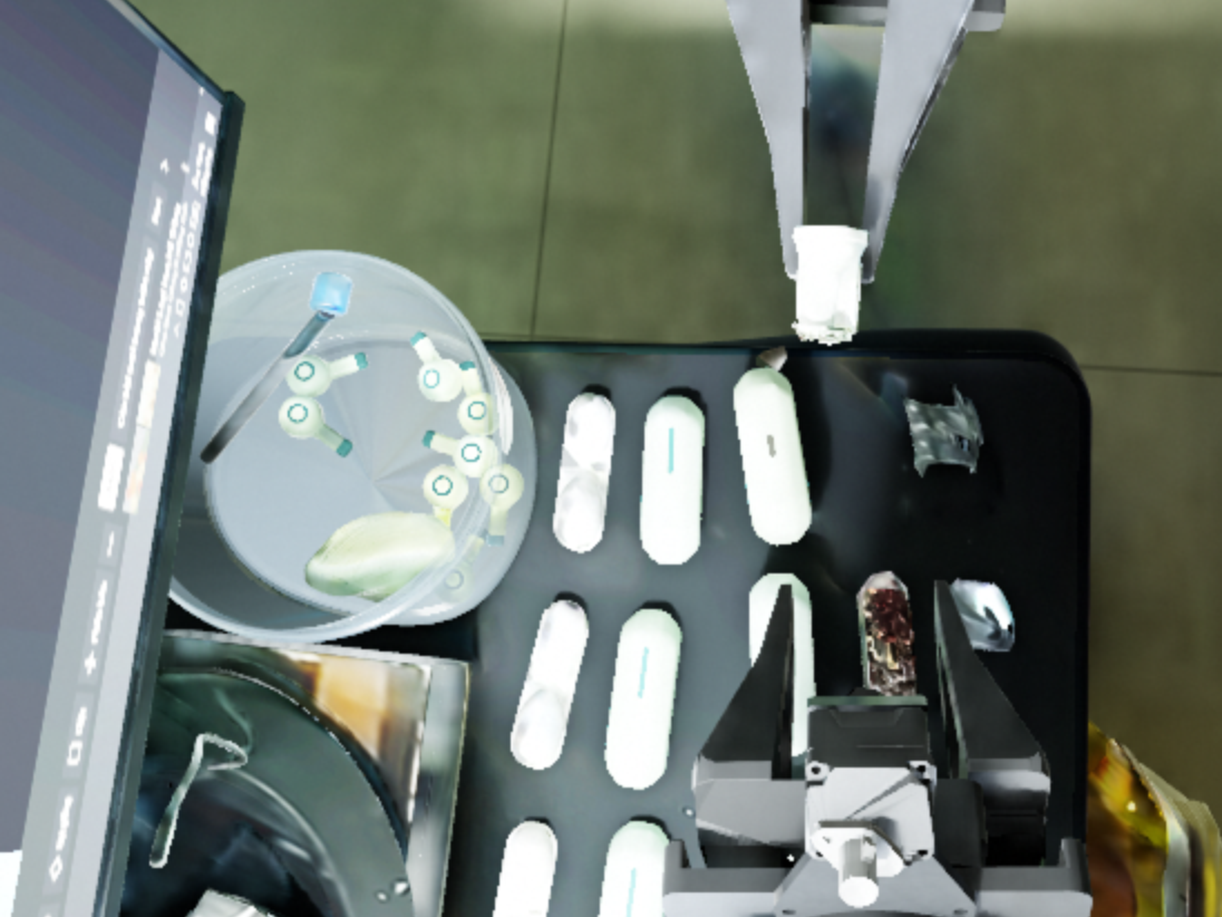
Question: Distance of the lid shell at column 641, row 889 from the lens?
Answer: Its depth is about 50.8 cm.

Question: What's the as-the-crow-flies distance from the lid shell at column 641, row 889 to the earbud at column 317, row 371?
Answer: I'd say 21.1 cm.

Question: How long is the pale green bottom shell at column 772, row 518 from one end to the other?
Answer: I'd put the pale green bottom shell at column 772, row 518 at 6.1 cm.

